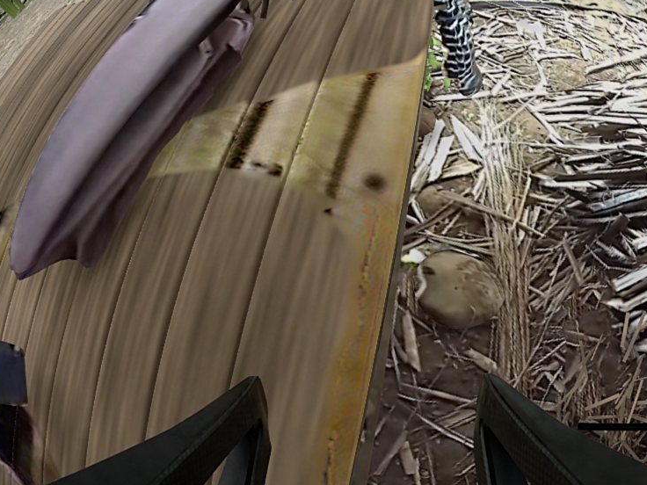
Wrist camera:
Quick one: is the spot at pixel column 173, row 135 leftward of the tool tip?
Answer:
Yes
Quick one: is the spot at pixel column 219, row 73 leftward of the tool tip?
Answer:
Yes
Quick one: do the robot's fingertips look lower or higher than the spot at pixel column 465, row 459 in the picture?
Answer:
Higher
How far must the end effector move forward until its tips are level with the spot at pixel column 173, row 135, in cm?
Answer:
Roughly 13.6 cm
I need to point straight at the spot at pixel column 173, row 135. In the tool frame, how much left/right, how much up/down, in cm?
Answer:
Left by 12.1 cm, up by 6.2 cm
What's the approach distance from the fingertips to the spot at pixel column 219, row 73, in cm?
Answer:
Roughly 17.0 cm
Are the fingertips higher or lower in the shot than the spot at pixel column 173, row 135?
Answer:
Lower
